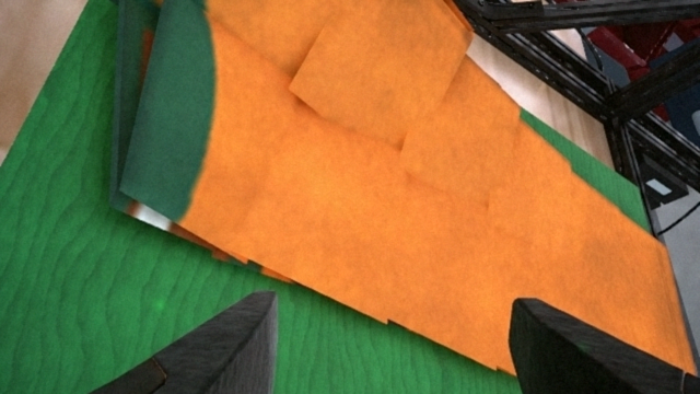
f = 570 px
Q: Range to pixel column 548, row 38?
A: 68.1 centimeters.
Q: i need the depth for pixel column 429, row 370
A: 25.3 centimeters.
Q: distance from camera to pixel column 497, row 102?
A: 33.6 centimeters.
